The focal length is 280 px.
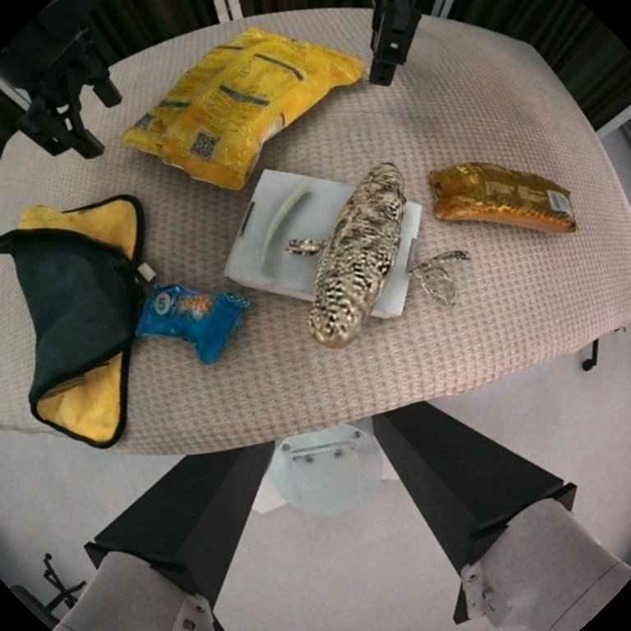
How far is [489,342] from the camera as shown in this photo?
23.3 centimetres

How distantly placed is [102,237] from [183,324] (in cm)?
15.2

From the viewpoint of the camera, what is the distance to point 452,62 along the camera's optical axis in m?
0.261

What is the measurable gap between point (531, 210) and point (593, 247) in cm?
18.0

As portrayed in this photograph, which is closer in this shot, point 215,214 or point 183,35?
point 215,214

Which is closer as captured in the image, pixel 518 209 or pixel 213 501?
pixel 518 209

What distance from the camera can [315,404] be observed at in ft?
0.754

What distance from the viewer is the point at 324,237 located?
0.199 m

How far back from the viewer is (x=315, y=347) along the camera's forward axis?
23.2 centimetres

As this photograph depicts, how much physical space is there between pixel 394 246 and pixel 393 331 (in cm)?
9.4

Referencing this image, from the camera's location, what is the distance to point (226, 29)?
26.6 centimetres

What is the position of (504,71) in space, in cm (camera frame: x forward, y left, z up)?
(26.3, -30.9, 39.7)

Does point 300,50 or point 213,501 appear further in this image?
point 213,501

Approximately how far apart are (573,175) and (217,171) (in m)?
0.464

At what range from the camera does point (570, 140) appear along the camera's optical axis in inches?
10.01

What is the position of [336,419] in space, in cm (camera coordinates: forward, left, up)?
(22.9, -1.8, -8.8)

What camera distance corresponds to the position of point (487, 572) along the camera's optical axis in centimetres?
17.9
